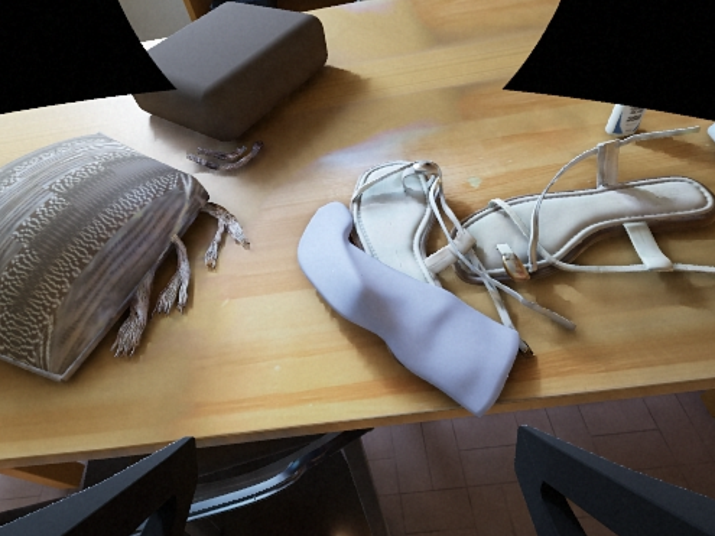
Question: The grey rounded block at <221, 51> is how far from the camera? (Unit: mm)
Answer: 563 millimetres

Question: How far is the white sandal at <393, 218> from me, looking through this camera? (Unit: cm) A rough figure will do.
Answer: 44 centimetres

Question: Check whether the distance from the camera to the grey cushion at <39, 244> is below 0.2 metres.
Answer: no

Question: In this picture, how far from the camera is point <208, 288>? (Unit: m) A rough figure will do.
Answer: 0.43 metres

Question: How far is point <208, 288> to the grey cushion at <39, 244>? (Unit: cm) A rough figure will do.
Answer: 16 centimetres

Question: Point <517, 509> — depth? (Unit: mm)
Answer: 961 millimetres

